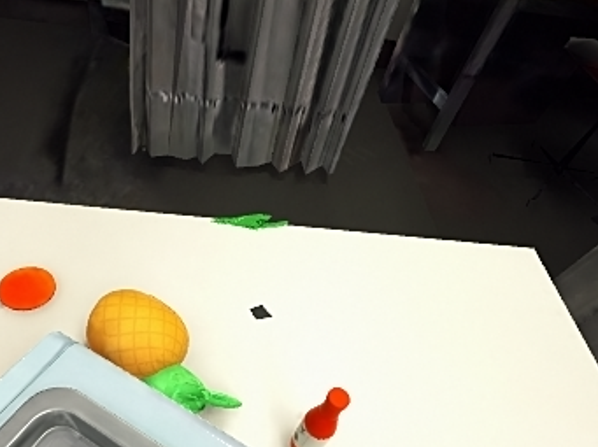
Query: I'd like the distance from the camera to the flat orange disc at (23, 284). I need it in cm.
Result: 43.6
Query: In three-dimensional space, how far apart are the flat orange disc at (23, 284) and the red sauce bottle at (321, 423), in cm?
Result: 35.8
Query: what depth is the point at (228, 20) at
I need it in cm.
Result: 158.3
